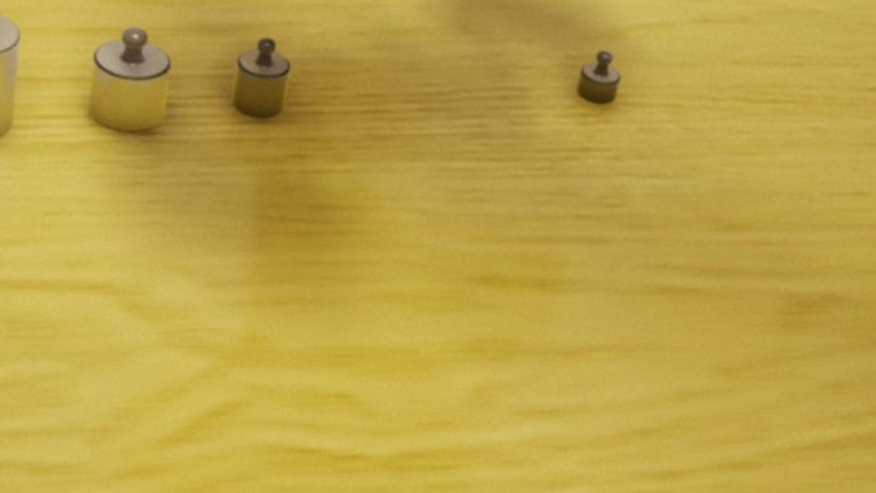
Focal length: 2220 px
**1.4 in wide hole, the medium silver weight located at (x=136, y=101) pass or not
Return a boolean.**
true

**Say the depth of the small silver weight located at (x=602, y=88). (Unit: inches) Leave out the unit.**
24.9

